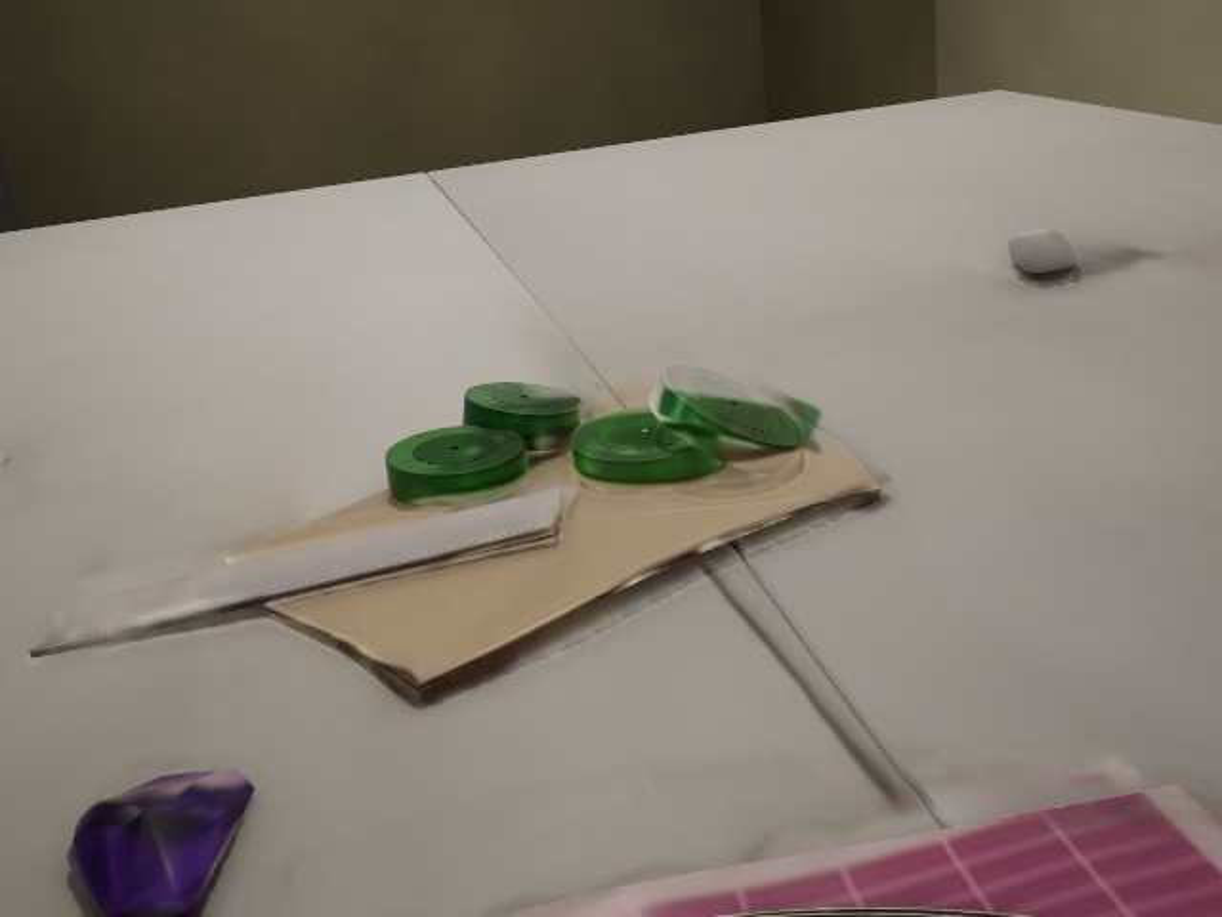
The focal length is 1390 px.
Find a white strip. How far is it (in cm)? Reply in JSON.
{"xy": [398, 547], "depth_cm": 62.6}
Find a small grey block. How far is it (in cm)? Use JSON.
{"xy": [1047, 255], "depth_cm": 98.5}
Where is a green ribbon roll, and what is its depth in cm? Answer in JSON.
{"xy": [463, 465], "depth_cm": 69.2}
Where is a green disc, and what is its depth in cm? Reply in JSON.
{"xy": [741, 428], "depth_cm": 67.1}
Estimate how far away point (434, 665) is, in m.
0.533
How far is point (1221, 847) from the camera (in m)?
0.379
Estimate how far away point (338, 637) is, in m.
0.569
